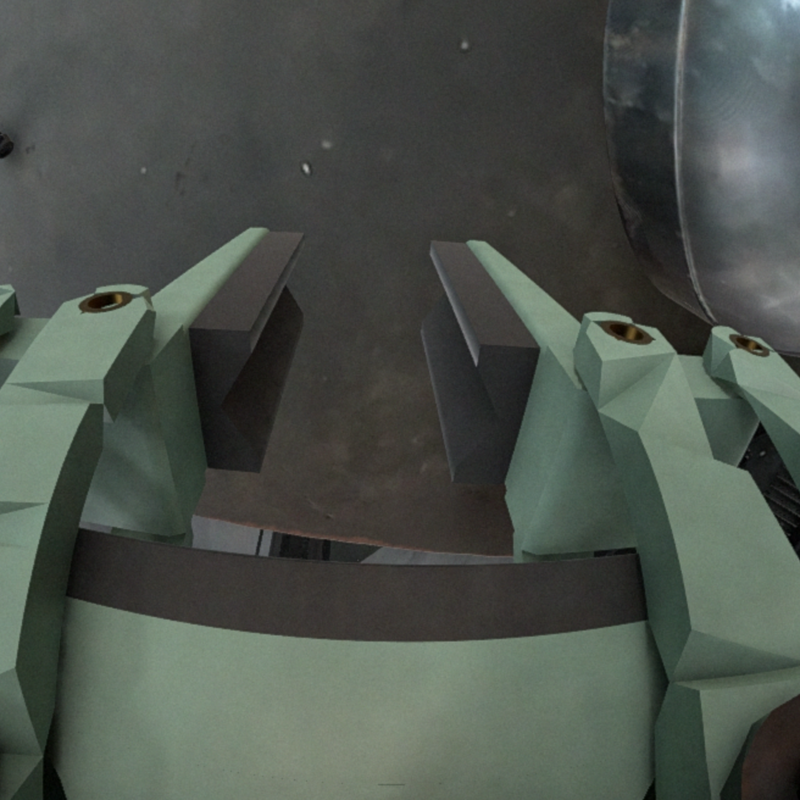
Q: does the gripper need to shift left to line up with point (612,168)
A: no
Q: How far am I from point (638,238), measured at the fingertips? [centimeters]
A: 7.1 cm
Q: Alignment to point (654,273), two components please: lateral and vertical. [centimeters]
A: 7.9 cm right, then 0.1 cm up
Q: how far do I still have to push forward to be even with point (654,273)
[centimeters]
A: 1.6 cm
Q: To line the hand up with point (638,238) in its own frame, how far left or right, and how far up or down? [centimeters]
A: 6.9 cm right, then 1.1 cm up
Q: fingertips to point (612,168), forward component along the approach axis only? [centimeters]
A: 1.2 cm
